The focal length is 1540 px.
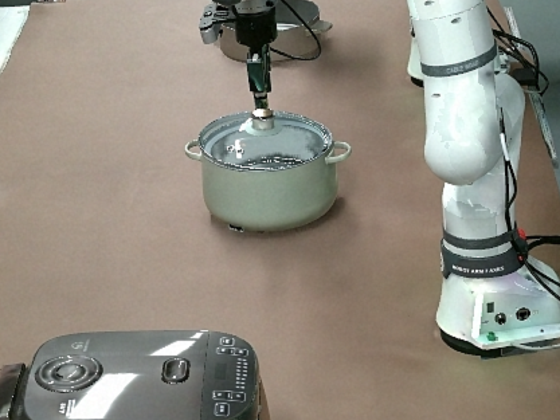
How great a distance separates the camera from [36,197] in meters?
2.996

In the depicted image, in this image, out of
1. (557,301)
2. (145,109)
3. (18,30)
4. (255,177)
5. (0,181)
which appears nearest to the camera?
(557,301)

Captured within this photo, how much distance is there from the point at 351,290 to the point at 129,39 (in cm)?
136.9

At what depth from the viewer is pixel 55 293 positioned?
2.656 metres

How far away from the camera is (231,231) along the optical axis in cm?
281.2

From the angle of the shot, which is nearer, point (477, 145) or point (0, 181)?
point (477, 145)

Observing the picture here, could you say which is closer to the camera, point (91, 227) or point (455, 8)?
point (455, 8)

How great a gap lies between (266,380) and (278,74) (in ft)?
4.089

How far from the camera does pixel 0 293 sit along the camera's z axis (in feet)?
8.762

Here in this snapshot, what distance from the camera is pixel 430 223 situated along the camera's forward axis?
9.130ft

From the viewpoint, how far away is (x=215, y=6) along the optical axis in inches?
108.27

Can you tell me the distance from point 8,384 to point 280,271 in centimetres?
71.2

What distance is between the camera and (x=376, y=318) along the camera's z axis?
8.212 feet

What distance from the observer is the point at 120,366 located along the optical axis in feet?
6.738

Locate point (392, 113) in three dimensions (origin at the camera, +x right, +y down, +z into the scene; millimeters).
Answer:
(238, -204, 3234)

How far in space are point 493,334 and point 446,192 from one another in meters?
0.234

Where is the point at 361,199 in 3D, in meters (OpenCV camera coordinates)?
(0.154, -0.020, 2.889)
